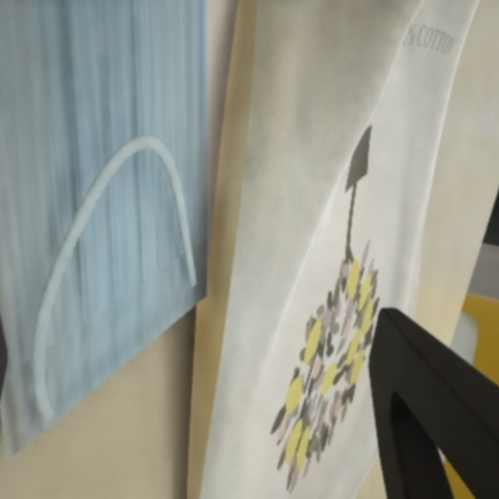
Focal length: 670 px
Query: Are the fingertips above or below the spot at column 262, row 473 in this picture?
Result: The fingertips appear above the spot at column 262, row 473 in the picture.
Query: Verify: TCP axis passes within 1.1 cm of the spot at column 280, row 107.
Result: No
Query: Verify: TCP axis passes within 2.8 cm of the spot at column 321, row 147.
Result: No
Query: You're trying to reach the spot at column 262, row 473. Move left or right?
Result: Right, no doubt.
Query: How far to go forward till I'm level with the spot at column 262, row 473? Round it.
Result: Something like 12 cm.
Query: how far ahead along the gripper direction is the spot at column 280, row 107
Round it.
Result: It's 12 cm.
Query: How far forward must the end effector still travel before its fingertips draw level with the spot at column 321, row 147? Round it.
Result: I'd say 14 cm.
